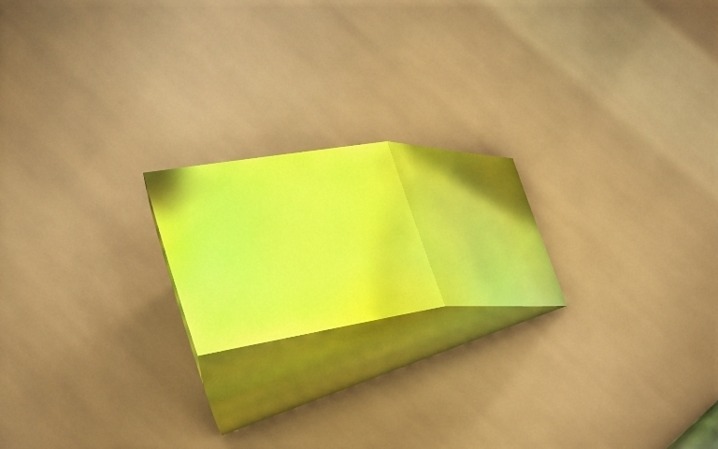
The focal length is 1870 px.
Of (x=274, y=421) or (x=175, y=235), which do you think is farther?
(x=274, y=421)

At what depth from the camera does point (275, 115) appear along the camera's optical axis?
44.6 cm

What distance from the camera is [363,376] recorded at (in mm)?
423

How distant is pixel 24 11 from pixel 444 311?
0.450 feet

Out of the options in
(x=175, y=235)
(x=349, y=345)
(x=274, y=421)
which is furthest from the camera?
(x=274, y=421)

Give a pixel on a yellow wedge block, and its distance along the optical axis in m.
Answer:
[430,224], 0.396 m

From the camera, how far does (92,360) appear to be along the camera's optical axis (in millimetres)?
432

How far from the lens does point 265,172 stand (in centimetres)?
37.5

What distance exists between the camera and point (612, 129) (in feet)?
1.454

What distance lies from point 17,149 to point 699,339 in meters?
0.166

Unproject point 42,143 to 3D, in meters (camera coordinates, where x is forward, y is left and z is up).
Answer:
(0.446, 0.075, 0.019)

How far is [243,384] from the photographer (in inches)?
15.21

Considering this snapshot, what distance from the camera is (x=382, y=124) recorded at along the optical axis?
445mm

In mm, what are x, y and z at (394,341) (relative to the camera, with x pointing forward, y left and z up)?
(401, -8, -25)

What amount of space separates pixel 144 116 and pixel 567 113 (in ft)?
0.330

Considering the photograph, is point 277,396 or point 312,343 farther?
point 277,396

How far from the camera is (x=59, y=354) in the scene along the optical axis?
17.04 inches

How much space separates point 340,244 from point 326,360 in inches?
1.16
